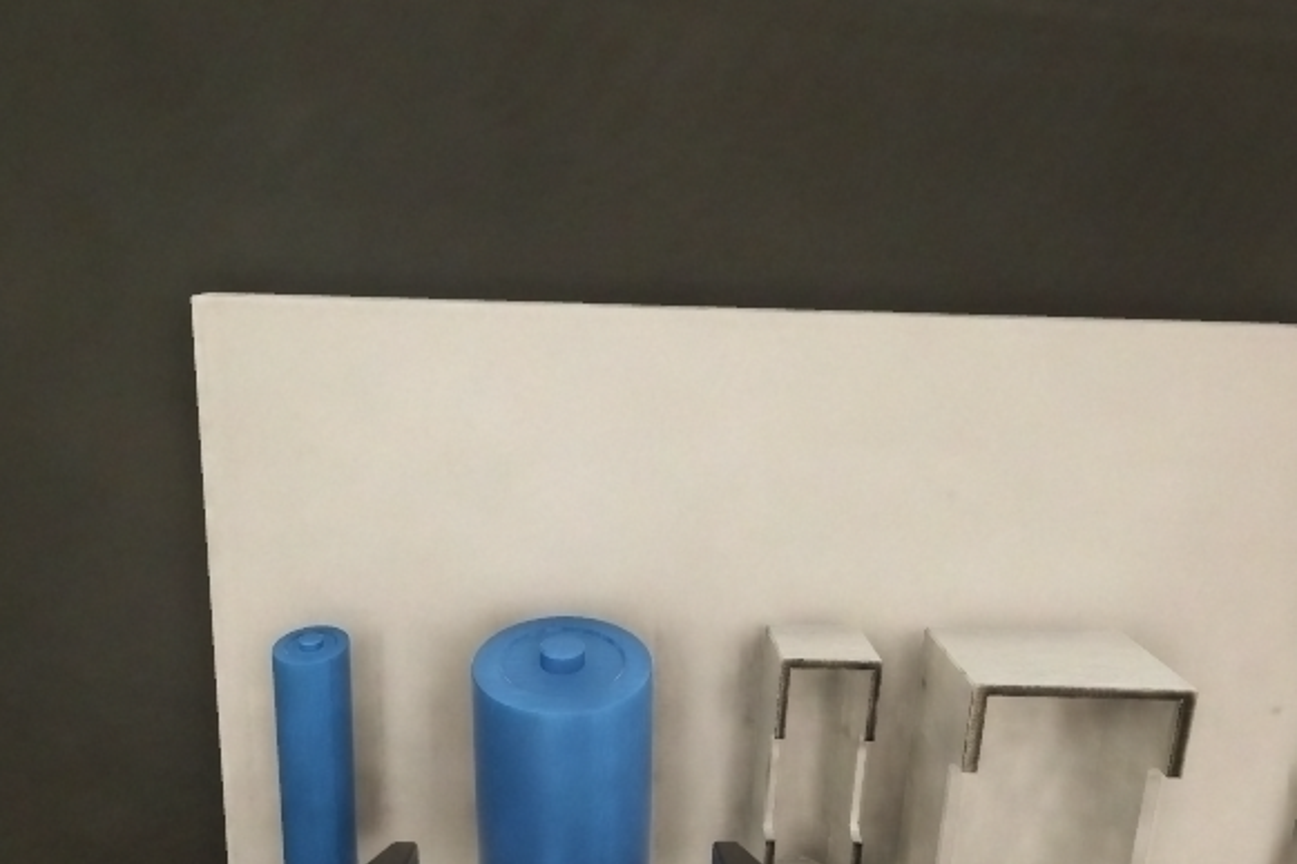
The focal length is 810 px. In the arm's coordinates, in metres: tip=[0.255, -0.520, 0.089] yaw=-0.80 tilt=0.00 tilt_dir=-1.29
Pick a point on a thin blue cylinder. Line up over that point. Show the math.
Thin blue cylinder: at (322, 720)
Going straight down, the gripper lands at: (568, 735)
Gap right in the picture ≈ -0.045 m
Gap up in the picture ≈ 0.012 m
Picture right, in the arm's axes = (cos(yaw), sin(yaw)) = (cos(-0.80), sin(-0.80)) = (0.697, -0.717)
Picture up, in the arm's axes = (-sin(yaw), cos(yaw)) = (0.717, 0.697)
Move = gap right * picture right + gap up * picture up = -0.045 * (0.697, -0.717) + 0.012 * (0.717, 0.697) = (-0.023, 0.041) m
Target = tip + move = (0.255, -0.520) + (-0.023, 0.041) = (0.232, -0.479) m
Length of the move = sqrt((-0.023)^2 + 0.041^2) = 0.047 m
Lined up already (within 0.02 m)? 0.047 >= 0.02, so no
